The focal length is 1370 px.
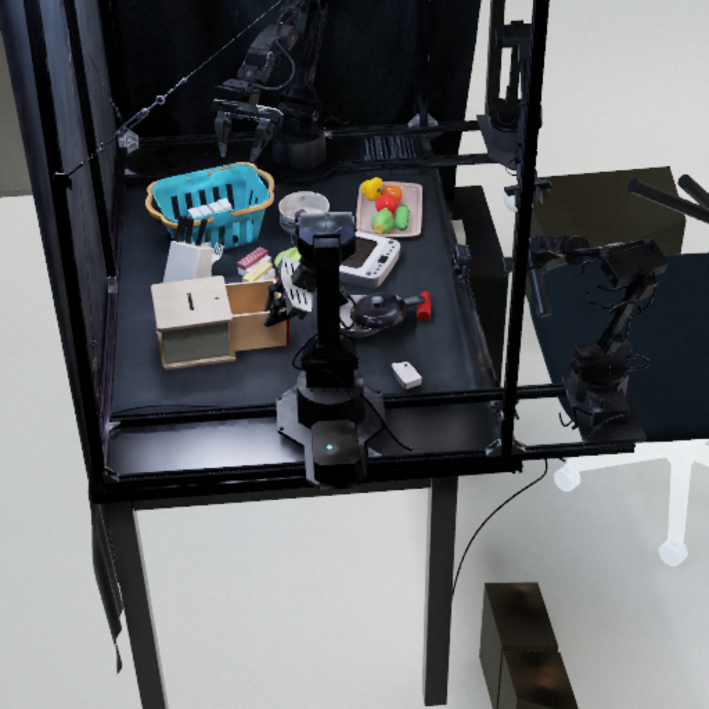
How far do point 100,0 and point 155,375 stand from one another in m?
0.989

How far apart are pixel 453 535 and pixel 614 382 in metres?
0.433

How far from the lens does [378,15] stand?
324.5 centimetres

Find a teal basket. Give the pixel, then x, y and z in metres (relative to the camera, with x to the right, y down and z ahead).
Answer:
[161, 191], at (-0.431, -0.363, 3.047)

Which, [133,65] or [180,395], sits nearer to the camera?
[180,395]

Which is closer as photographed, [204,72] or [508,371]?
[508,371]

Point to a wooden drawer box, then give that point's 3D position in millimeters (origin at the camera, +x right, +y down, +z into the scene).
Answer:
[182,320], at (-337, -66, 2676)

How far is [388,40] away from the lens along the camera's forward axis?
3.294m

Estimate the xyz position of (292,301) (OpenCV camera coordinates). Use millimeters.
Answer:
(-118, -102, 2626)

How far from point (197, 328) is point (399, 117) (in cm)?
104.2

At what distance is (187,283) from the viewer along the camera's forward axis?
2.770 metres

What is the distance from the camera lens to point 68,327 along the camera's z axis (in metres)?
2.310

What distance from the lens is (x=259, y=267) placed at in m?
2.936

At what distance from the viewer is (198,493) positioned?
2491mm

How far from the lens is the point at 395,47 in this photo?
3.311 metres

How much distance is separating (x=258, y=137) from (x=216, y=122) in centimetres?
9.9

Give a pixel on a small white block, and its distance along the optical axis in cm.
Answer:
[414,378], 267.2 cm

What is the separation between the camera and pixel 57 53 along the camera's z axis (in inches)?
95.02

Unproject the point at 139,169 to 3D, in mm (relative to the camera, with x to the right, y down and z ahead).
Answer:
(-522, -448, 3314)
